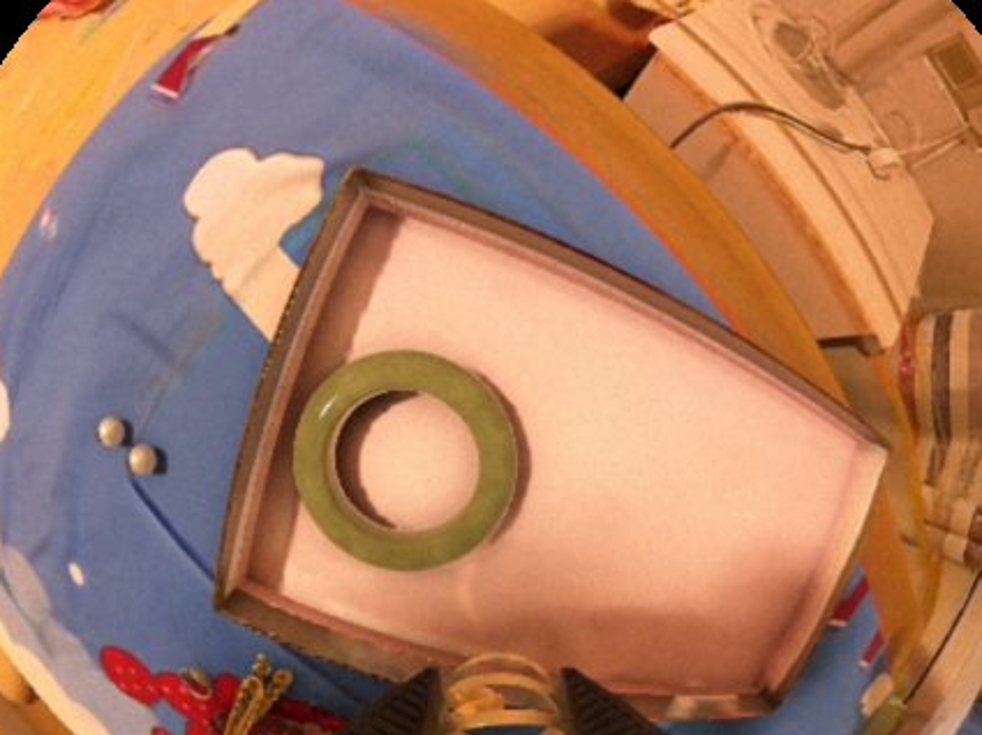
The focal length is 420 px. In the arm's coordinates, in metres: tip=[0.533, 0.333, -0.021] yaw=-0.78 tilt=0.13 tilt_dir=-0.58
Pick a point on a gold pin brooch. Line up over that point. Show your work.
Gold pin brooch: pixel (266, 703)
Going straight down, the gripper lands at: (485, 621)
Gap right in the image ≈ -0.113 m
Gap up in the image ≈ -0.055 m
Image right, in the arm's axes = (cos(yaw), sin(yaw)) = (cos(-0.78), sin(-0.78)) = (0.711, -0.703)
Image up, in the arm's axes = (-sin(yaw), cos(yaw)) = (0.703, 0.711)
Move = gap right × image right + gap up × image up = -0.113 × (0.711, -0.703) + (-0.055) × (0.703, 0.711) = (-0.119, 0.040) m
Target = tip + move = (0.533, 0.333) + (-0.119, 0.040) = (0.414, 0.373) m
Length of the move = √((-0.119)² + 0.040²) = 0.126 m
Lined up already (within 0.02 m)? 0.126 ≥ 0.02, so no
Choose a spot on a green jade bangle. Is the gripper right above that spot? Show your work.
Green jade bangle: pixel (444, 380)
Going straight down, the gripper lands at: (485, 621)
Gap right in the image ≈ -0.014 m
Gap up in the image ≈ 0.103 m
Image right, in the arm's axes = (cos(yaw), sin(yaw)) = (cos(-0.78), sin(-0.78)) = (0.711, -0.703)
Image up, in the arm's axes = (-sin(yaw), cos(yaw)) = (0.703, 0.711)
Move = gap right × image right + gap up × image up = -0.014 × (0.711, -0.703) + 0.103 × (0.703, 0.711) = (0.062, 0.083) m
Target = tip + move = (0.533, 0.333) + (0.062, 0.083) = (0.595, 0.416) m
Length of the move = √(0.062² + 0.083²) = 0.104 m
Lined up (within 0.02 m)? 0.104 ≥ 0.02, so no
